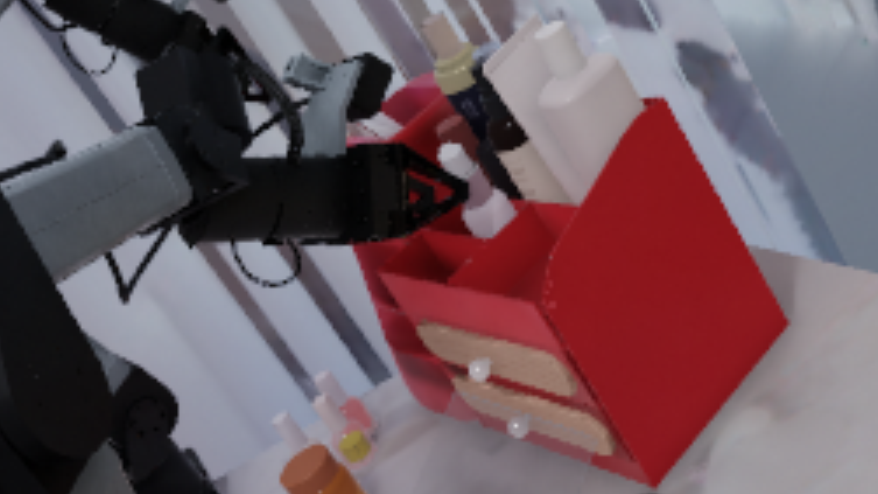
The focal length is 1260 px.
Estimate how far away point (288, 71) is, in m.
0.901
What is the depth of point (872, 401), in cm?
87.0
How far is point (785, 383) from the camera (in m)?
0.931
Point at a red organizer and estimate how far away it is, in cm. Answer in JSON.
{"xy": [592, 345], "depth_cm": 87.0}
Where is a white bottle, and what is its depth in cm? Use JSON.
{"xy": [596, 117], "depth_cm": 88.2}
